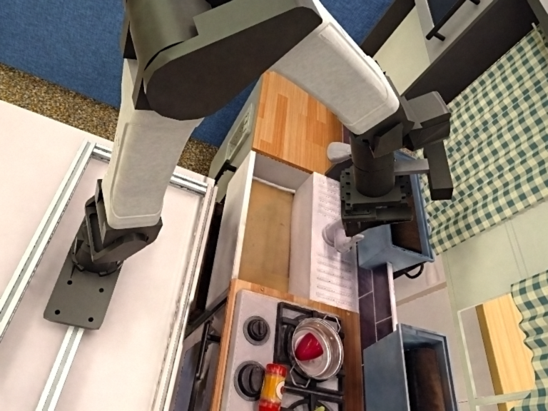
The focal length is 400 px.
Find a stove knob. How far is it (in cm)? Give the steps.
Location: (260, 330)
Edge pixels: (246, 330), (267, 330)
Apparent span = 267 - 246 = 21 px
True span ≈ 3.4 cm
Distance = focal length × true span / apparent span = 400 × 3.4 / 21 = 64.8 cm
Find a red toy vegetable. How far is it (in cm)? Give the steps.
Location: (310, 342)
Edge pixels: (299, 341), (315, 358)
Apparent span = √((315 - 299)² + (358 - 341)²) = 23 px
True span ≈ 3.6 cm
Distance = focal length × true span / apparent span = 400 × 3.6 / 23 = 62.6 cm
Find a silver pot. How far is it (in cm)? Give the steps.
Location: (331, 357)
Edge pixels: (311, 317), (318, 379)
Apparent span = √((318 - 311)² + (379 - 317)²) = 62 px
True span ≈ 9.6 cm
Distance = focal length × true span / apparent span = 400 × 9.6 / 62 = 61.9 cm
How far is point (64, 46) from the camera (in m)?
1.214
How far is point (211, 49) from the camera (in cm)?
24.3
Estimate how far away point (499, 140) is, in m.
0.603
